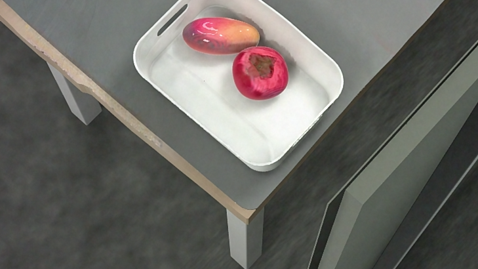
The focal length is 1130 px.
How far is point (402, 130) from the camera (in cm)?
70.4
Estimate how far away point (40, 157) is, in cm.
254.4
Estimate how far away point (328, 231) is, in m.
0.82
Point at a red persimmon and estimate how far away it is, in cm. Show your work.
Location: (257, 83)
Endpoints: (232, 73), (288, 73)
Apparent size = 288 - 232 = 56 px
True size ≈ 8.8 cm
Depth = focal length × true size / apparent size = 1130 × 8.8 / 56 = 177.6 cm
